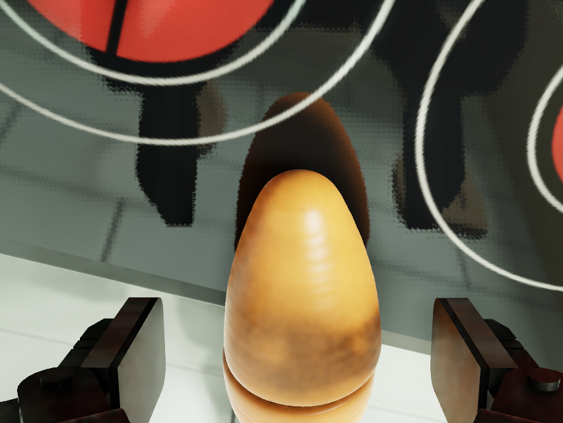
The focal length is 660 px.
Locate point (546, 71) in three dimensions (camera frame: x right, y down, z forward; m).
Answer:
(0.051, -0.027, 0.126)

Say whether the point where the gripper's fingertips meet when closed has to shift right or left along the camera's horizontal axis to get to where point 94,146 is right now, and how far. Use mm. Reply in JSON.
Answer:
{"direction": "left", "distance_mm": 43}

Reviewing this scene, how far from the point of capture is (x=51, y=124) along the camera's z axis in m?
0.137

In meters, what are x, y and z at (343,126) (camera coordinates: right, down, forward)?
(0.013, -0.017, 0.136)

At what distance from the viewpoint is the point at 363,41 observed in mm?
123

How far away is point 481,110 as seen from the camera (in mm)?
132

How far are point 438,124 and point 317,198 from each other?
0.102 feet

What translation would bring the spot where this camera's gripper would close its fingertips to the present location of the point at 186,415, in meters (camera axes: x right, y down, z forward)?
(-0.031, 0.030, 0.041)

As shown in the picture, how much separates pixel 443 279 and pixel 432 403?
0.067 metres

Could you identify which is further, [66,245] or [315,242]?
[66,245]

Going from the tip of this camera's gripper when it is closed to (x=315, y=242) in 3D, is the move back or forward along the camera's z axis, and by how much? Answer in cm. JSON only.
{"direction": "back", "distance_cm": 2.5}

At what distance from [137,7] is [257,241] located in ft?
0.159

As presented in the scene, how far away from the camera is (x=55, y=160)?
0.472 ft

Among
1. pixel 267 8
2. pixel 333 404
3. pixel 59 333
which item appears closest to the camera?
pixel 267 8

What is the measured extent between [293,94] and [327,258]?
0.033m

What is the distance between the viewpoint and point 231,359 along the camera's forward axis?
0.145 m

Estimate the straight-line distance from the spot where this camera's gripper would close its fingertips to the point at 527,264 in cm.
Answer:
6.0

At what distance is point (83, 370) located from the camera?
0.111 meters

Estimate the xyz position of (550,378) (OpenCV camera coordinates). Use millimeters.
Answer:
(43, 26, 104)

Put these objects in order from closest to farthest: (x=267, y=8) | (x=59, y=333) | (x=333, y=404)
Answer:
(x=267, y=8)
(x=333, y=404)
(x=59, y=333)

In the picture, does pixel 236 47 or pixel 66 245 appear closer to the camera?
pixel 236 47

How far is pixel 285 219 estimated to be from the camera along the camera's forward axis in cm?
12.5

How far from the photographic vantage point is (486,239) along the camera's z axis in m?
0.157

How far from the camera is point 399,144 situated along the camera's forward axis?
13.9 centimetres

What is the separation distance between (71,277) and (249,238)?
68 millimetres

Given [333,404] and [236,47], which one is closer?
[236,47]

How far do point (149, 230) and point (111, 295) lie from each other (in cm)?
3.3
